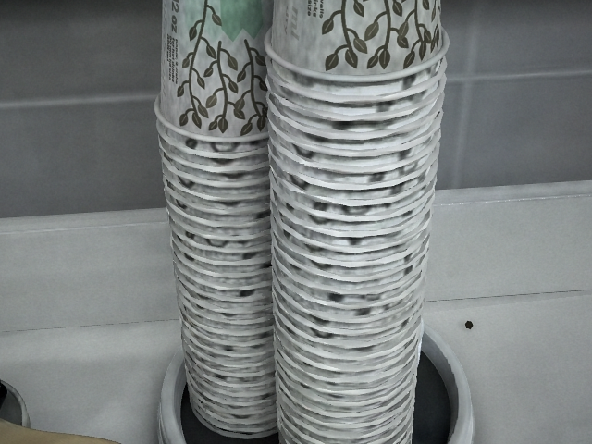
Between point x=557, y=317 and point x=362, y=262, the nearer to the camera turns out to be point x=362, y=262.
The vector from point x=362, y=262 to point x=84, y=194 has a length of 0.307 meters.
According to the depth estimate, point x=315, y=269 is 0.459 meters from the camera.
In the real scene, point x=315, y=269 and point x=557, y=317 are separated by 0.355 meters, point to point.
